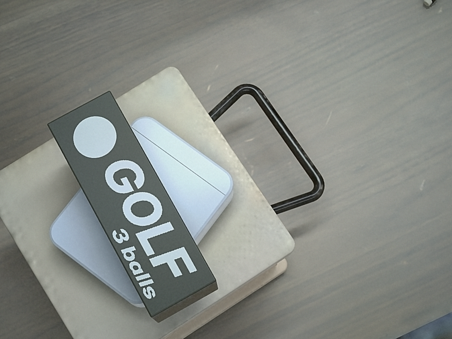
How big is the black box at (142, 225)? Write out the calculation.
True span ~ 13.2 cm
Endpoints: (77, 107), (187, 306)
Apparent span = sqrt((187 - 77)**2 + (306 - 107)**2) = 227 px
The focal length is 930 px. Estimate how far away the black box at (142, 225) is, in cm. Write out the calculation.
Distance from the camera = focal length * true span / apparent span = 930 * 13.2 / 227 = 54.1 cm
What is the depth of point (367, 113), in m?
0.729
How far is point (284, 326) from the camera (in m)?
0.692
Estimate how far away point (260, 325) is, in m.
0.693
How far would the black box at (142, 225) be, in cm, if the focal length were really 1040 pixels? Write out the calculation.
Distance from the camera = focal length * true span / apparent span = 1040 * 13.2 / 227 = 60.5 cm
